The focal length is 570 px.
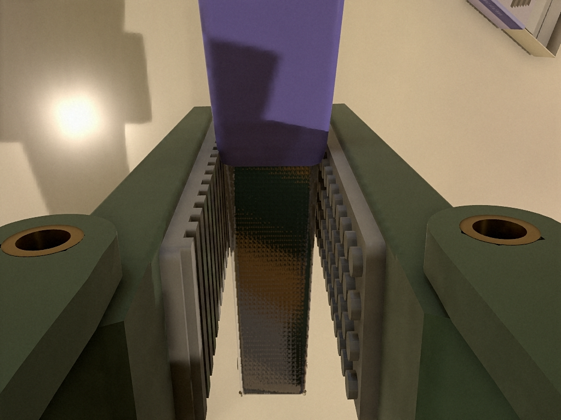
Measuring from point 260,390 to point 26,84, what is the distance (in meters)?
0.096

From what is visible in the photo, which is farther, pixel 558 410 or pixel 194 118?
pixel 194 118

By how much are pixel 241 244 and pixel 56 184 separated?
79 millimetres

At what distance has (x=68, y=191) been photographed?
0.522 ft

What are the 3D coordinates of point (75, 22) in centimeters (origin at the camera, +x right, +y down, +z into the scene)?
(-5.3, -4.9, 14.8)

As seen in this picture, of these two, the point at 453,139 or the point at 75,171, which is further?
the point at 453,139

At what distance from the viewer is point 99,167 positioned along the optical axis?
0.162 meters

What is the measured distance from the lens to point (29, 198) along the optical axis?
6.06 inches

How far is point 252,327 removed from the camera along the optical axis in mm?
112

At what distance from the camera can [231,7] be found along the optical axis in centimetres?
7.5

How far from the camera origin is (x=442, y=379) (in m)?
0.043

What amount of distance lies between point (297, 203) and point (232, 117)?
2.0 cm

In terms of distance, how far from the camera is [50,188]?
0.156 metres

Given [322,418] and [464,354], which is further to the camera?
[322,418]

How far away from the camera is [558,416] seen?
2.7 centimetres

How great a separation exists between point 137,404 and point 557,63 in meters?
0.282

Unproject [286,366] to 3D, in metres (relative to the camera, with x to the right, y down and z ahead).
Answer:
(0.001, 0.033, 0.119)
